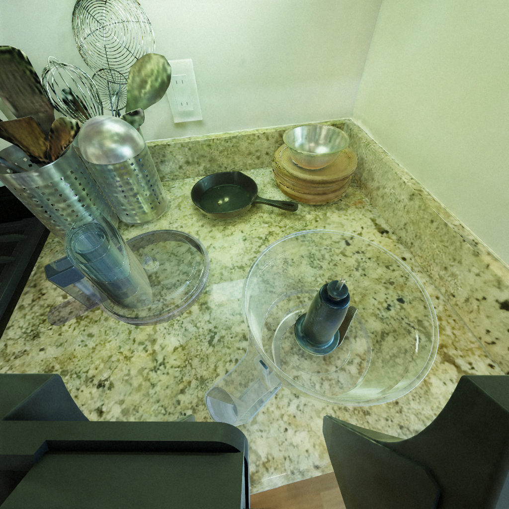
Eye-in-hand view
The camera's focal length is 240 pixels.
[INFO] the bowl real width (millimeters): 131
[INFO] distance the silver ladle at (107, 133) to the clear food processor lid at (162, 255) (millimeters): 203
